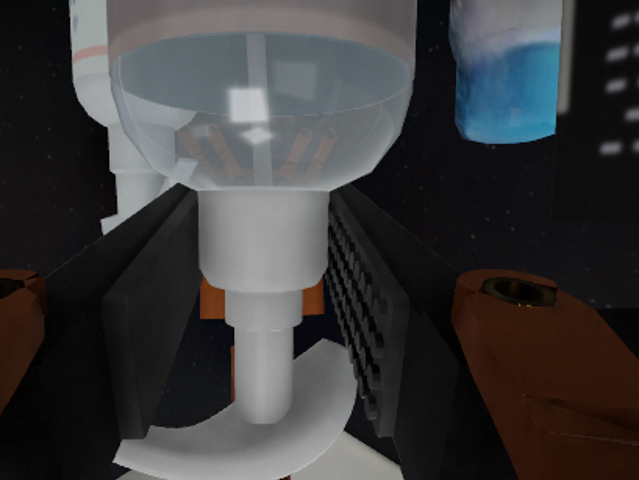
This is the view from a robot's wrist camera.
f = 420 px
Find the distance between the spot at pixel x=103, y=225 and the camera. 0.236 m
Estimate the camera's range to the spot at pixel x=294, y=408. 0.099 m
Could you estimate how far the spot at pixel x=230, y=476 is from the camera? 0.088 m
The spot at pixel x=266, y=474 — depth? 0.090 m
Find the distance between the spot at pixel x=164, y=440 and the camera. 0.085 m
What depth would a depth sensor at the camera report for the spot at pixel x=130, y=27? 0.068 m
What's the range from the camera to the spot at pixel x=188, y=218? 0.080 m
